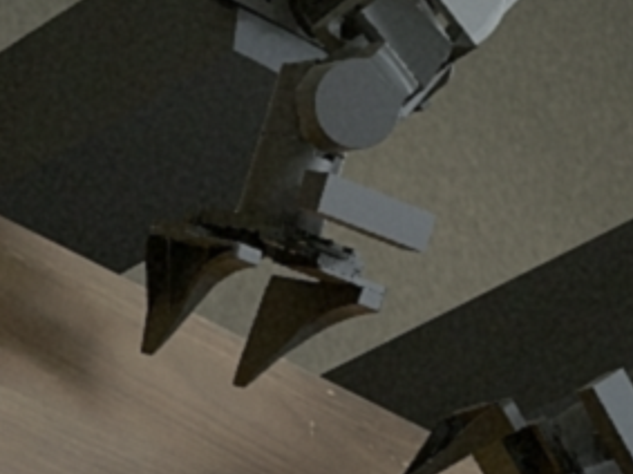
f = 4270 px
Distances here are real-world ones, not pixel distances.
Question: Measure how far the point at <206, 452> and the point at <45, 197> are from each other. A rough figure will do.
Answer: 0.4 m

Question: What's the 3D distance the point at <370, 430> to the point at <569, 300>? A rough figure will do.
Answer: 0.5 m

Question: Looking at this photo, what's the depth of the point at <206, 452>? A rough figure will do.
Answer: 2.9 m

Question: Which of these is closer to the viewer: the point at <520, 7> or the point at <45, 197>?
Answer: The point at <45, 197>

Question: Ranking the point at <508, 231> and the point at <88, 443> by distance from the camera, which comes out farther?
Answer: The point at <508, 231>

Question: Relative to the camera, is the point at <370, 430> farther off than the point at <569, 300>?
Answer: No

